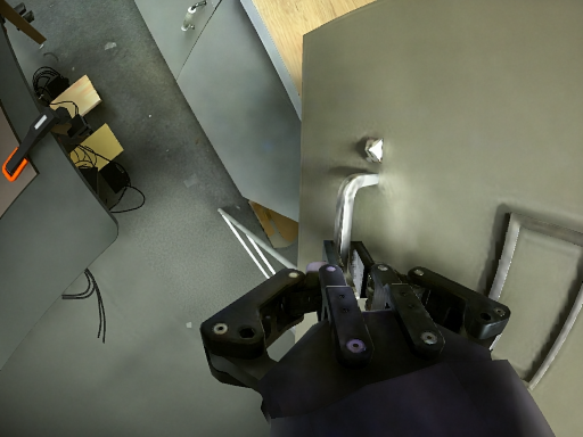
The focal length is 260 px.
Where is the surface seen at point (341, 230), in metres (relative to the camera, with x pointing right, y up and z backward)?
(0.031, -0.007, -0.157)

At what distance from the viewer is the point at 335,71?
17.9 cm

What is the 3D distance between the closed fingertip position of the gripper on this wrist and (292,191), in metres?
0.522

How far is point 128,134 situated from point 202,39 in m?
0.654

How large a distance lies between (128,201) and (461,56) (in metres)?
1.222

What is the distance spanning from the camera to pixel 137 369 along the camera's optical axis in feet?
3.837

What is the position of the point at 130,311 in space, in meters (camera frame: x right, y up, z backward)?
(-0.834, -0.480, -1.100)

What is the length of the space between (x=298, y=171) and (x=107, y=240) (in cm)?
41.6

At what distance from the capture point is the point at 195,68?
2.151 feet

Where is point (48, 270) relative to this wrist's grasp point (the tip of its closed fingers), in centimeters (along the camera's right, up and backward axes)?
(-36.9, -4.7, -6.8)

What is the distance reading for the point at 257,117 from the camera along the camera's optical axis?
562mm

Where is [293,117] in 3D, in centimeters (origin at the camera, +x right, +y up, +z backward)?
(0.3, 18.6, -45.4)

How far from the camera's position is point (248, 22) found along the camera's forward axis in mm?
349

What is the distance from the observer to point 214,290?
1339 millimetres

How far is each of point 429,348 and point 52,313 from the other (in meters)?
1.554

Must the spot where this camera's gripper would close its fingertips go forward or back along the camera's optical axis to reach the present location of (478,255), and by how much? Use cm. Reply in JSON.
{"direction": "back", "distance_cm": 6.3}

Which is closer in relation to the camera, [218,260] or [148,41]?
[148,41]

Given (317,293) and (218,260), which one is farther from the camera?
(218,260)

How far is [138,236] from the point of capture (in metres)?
1.059

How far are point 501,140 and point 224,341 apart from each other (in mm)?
145

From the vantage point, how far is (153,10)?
60.1cm

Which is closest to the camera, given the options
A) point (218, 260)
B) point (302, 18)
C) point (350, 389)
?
point (350, 389)

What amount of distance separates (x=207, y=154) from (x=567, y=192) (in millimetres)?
1235

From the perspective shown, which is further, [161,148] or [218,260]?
[218,260]

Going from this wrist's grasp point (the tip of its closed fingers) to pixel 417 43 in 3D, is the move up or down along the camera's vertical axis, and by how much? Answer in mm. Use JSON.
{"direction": "up", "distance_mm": 128}

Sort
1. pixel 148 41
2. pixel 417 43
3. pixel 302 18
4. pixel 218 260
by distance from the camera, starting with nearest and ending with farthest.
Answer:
pixel 417 43 → pixel 302 18 → pixel 148 41 → pixel 218 260

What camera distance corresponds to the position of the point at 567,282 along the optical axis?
66 mm
